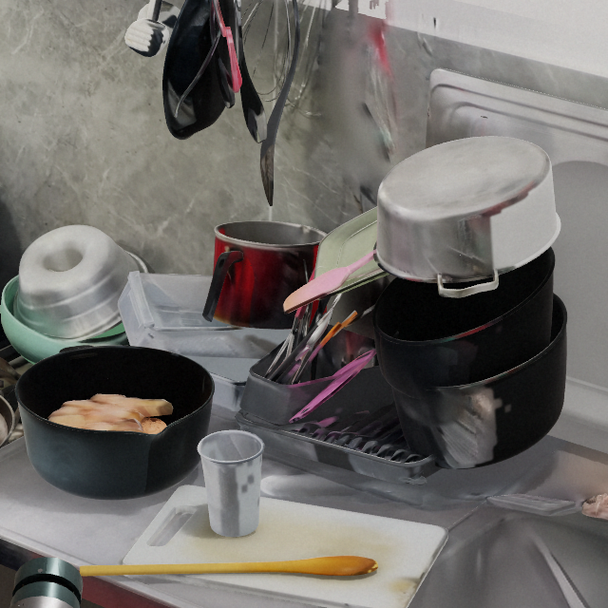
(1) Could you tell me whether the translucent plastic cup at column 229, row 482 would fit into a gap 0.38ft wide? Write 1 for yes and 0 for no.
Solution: 1
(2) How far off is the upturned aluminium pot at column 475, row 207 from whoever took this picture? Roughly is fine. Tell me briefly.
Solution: Roughly 8ft.
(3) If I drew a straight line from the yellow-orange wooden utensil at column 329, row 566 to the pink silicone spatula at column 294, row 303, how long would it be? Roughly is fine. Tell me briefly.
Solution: Close to 1ft.
